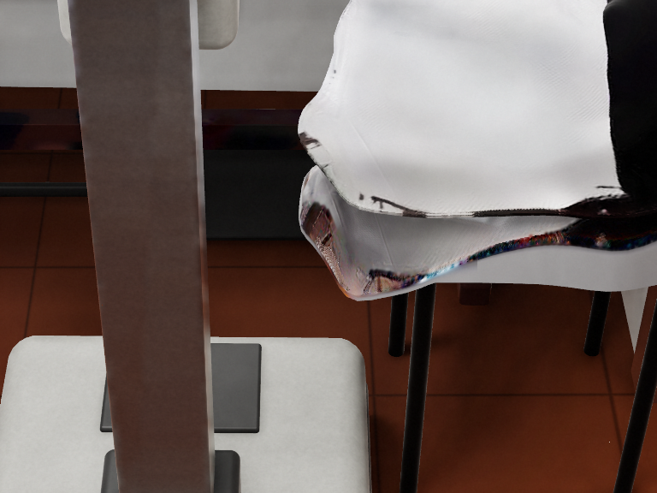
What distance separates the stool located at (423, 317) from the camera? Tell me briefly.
About 199 centimeters.
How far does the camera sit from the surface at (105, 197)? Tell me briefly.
The surface at (105, 197) sits about 154 centimeters away.
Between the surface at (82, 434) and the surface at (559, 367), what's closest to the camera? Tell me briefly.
The surface at (82, 434) is the nearer one.
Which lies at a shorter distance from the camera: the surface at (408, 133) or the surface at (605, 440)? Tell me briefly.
It looks like the surface at (408, 133) is nearer.
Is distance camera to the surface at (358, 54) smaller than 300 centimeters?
yes
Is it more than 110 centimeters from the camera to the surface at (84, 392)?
yes
